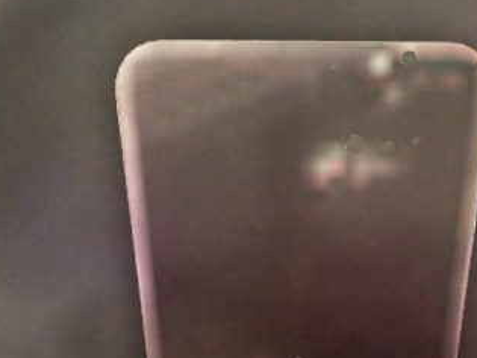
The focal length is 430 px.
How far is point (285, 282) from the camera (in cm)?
10.4
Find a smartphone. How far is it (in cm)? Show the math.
Position in the image: (324, 345)
Opposite edges: (134, 251), (472, 251)
Span in pixels = 472 − 134 = 338 px
Actual span ≈ 7.9 cm
Depth = focal length × actual span ÷ span in pixels = 430 × 7.9 ÷ 338 = 10.1 cm
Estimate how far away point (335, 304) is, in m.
0.106
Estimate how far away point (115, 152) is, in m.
0.102
